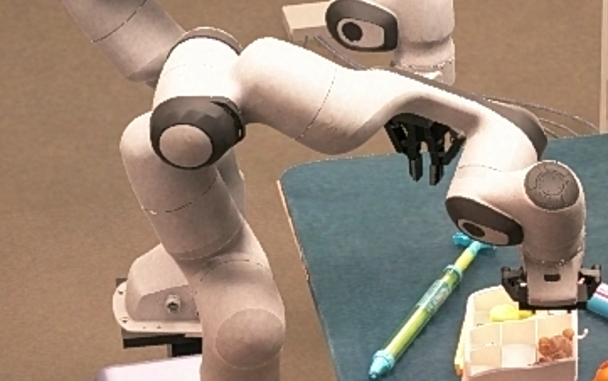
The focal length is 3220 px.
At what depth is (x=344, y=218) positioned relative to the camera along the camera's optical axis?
514.1cm

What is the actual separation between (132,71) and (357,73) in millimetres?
655

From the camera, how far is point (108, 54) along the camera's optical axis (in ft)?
15.343

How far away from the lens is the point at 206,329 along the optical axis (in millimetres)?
4251

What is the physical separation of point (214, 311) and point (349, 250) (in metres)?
0.849

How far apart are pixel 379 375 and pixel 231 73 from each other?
2.655ft

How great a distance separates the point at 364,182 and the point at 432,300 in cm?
41.5

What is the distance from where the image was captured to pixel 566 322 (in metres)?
4.457

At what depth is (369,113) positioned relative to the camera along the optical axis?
160.44 inches

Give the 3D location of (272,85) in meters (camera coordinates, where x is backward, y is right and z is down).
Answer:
(-4.043, -0.040, -0.132)

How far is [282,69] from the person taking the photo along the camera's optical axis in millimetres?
4044

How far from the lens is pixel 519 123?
4156mm

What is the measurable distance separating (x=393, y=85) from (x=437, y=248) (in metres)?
0.974

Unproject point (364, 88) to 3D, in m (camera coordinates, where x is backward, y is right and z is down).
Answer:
(-4.083, 0.077, -0.129)

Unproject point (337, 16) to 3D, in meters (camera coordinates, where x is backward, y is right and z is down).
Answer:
(-4.507, 0.047, -0.244)

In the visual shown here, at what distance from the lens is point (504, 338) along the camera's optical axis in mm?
4475

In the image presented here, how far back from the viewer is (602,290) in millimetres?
4856

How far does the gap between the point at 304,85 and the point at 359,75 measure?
3.51 inches
